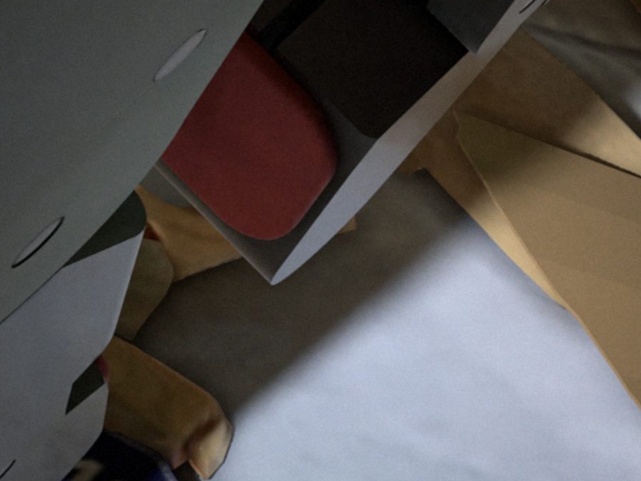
depth to the point at x=575, y=336 (cm)	47.0
est. distance the point at x=575, y=336 to the point at x=67, y=448 (cm)	12.3
3D dist the point at x=560, y=254 to the point at x=212, y=195 (cm)	6.6
foreground pick, the point at x=174, y=195 vs the point at x=67, y=448	point at x=67, y=448
depth reading for the point at x=212, y=195 (cm)	39.4
the point at x=297, y=327 depth from viewpoint (cm)	47.1
depth reading for the point at x=270, y=38 (cm)	38.3
the point at x=560, y=254 observed depth (cm)	43.6
